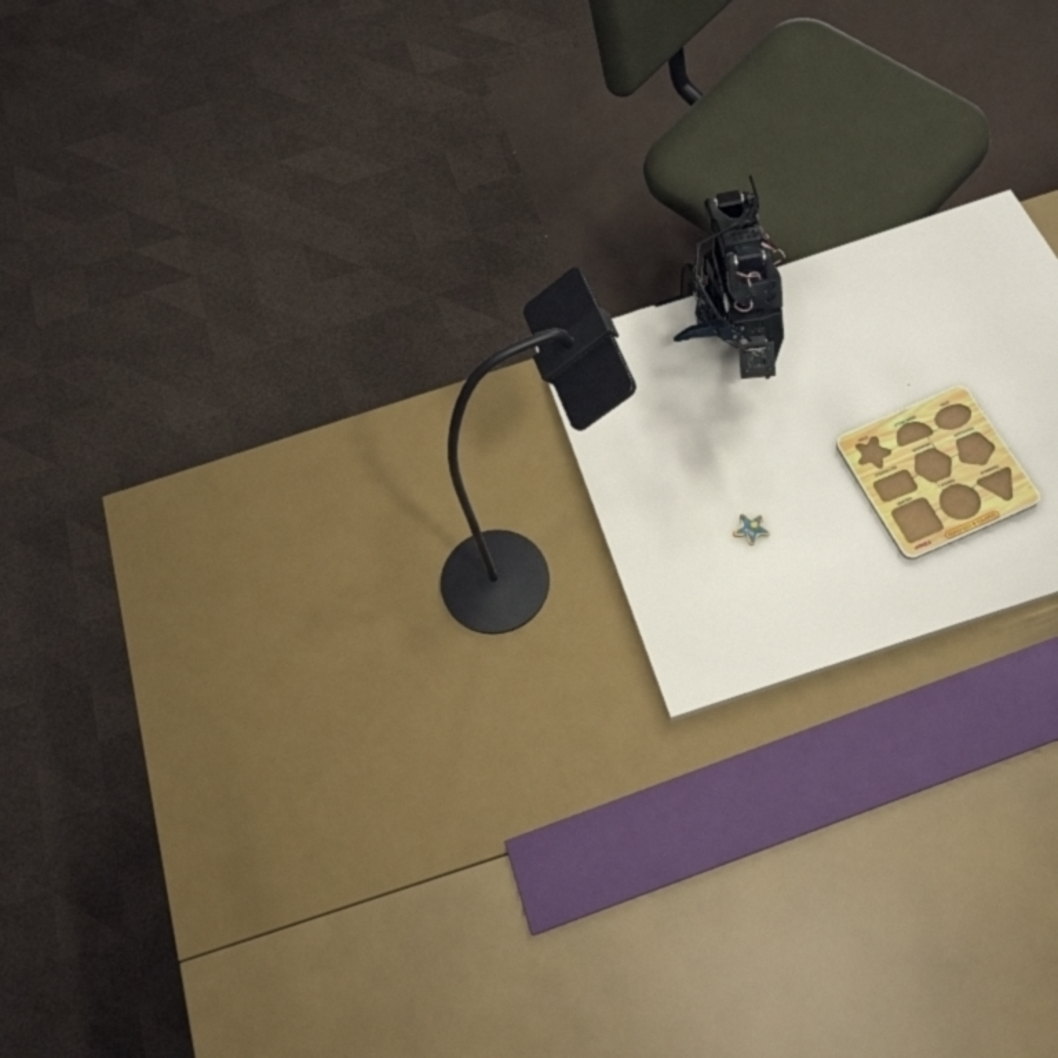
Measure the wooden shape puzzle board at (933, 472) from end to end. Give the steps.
Physical span: about 18.9 cm
Edges: (868, 501), (1004, 441)
Span in pixels = sqrt((1004 - 868)^2 + (501 - 441)^2) = 149 px
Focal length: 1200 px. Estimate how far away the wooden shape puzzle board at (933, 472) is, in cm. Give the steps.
Distance = focal length * physical span / span in pixels = 1200 * 18.9 / 149 = 152.2 cm
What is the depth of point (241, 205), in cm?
278.0
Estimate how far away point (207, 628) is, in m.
1.548
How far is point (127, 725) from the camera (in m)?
2.296
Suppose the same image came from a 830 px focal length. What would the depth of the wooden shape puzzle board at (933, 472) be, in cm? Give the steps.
Distance = focal length * physical span / span in pixels = 830 * 18.9 / 149 = 105.3 cm
